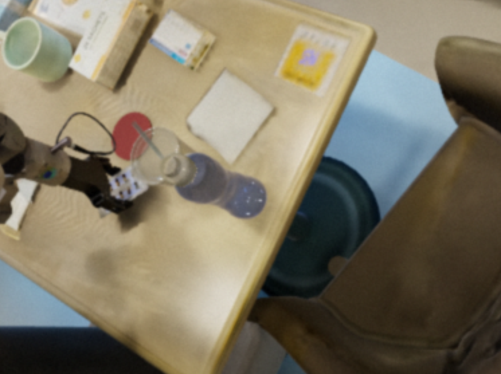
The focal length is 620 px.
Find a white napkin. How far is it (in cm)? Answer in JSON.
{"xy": [245, 110], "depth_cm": 101.9}
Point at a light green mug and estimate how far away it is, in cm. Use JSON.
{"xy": [26, 44], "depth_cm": 121.0}
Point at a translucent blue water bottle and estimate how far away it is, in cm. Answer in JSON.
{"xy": [241, 203], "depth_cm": 93.0}
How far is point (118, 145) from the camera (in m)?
1.123
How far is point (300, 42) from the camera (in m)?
1.004
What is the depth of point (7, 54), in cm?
117.4
